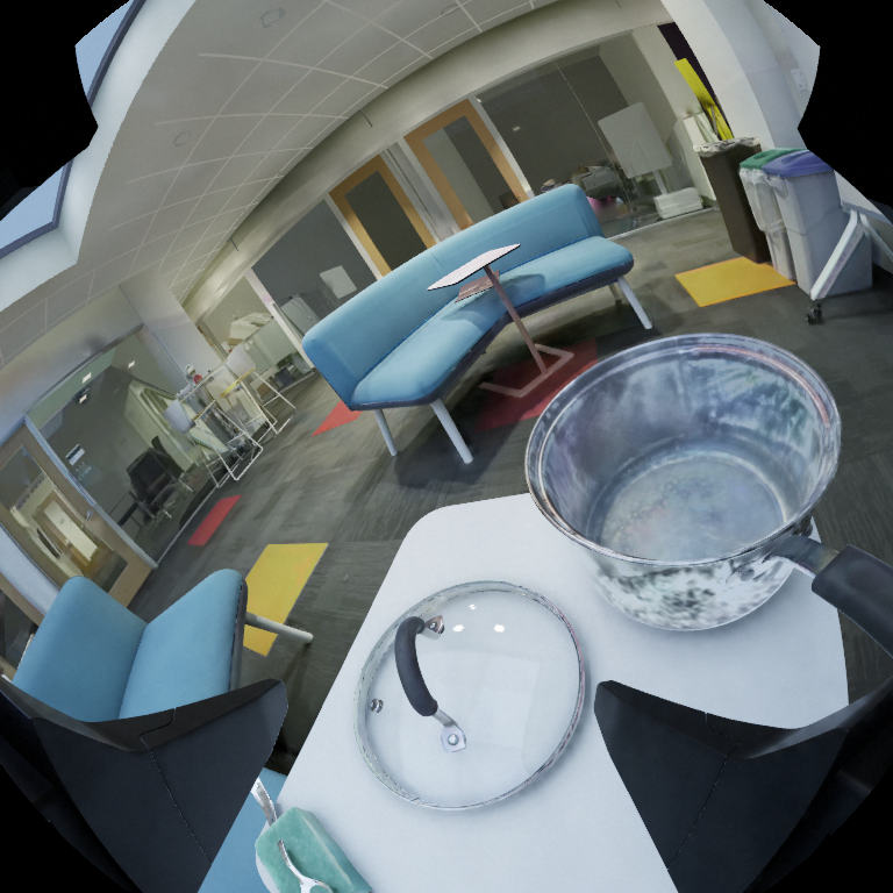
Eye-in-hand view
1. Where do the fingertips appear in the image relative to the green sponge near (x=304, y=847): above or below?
above
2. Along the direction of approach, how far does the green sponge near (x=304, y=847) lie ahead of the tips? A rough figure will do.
about 6cm
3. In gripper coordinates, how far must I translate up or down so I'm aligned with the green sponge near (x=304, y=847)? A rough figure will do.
down by 19cm
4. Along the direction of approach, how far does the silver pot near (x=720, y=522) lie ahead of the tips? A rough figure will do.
about 11cm
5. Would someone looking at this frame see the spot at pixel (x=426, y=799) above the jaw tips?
no
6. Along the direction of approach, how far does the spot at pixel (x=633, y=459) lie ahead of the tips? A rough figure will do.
about 19cm
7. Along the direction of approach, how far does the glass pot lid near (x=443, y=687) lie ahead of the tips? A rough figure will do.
about 11cm
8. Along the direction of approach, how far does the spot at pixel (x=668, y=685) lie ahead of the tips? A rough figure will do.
about 7cm
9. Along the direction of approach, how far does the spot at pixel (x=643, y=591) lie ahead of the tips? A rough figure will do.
about 7cm
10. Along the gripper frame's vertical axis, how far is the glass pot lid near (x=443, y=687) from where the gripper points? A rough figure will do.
down by 7cm
